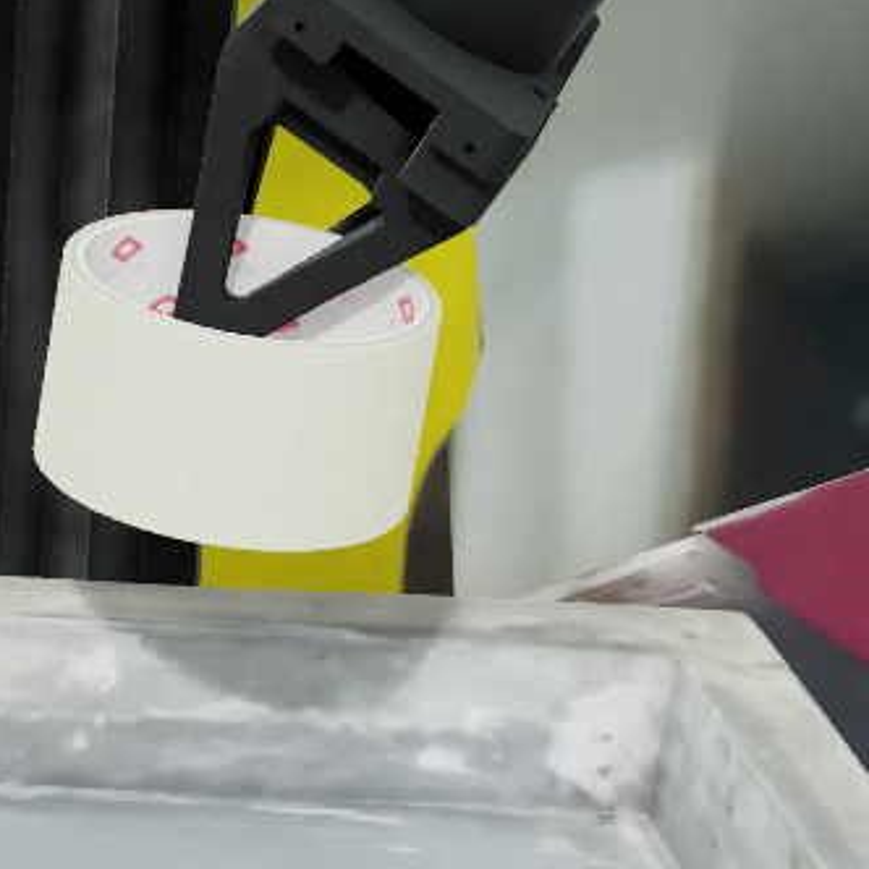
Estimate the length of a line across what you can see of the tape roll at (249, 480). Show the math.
Real span ≈ 8.4 cm
Opposite edges: (47, 350), (423, 416)
Span in the image = √((423 − 47)² + (416 − 350)²) = 382 px
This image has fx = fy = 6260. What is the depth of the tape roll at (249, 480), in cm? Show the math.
Distance from the camera = focal length × real span / span in the image = 6260 × 8.4 / 382 = 137.7 cm
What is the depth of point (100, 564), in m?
1.958
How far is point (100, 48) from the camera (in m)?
1.862
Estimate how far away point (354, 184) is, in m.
2.685
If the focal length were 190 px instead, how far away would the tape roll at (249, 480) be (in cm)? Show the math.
Distance from the camera = focal length × real span / span in the image = 190 × 8.4 / 382 = 4.2 cm
